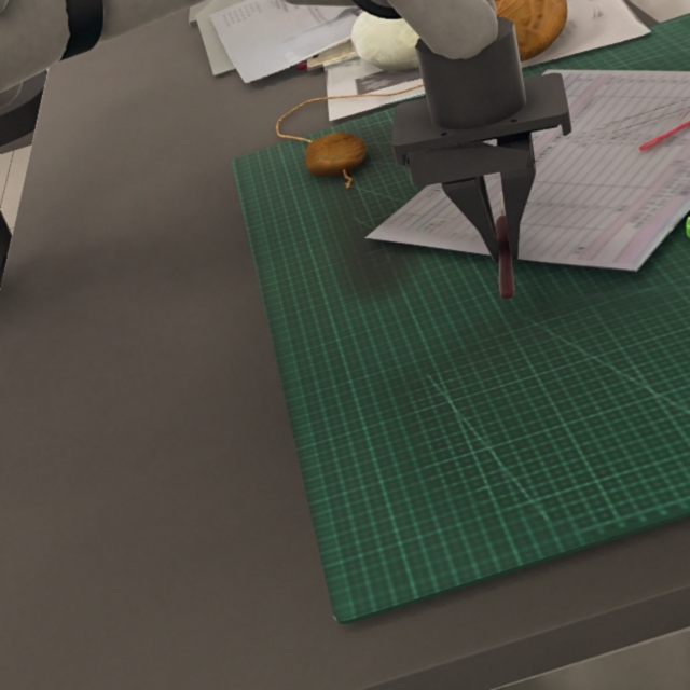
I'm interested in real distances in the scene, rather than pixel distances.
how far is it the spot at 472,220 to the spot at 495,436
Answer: roughly 14.7 centimetres
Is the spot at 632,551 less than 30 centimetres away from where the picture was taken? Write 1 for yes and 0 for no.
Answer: 0
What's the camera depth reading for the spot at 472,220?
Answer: roughly 70.8 centimetres
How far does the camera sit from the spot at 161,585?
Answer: roughly 60.6 centimetres
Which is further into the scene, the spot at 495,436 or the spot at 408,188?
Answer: the spot at 408,188
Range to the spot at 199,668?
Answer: roughly 55.0 centimetres
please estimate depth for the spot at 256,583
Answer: roughly 58.9 centimetres
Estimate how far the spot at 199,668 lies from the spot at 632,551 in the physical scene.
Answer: roughly 20.8 centimetres
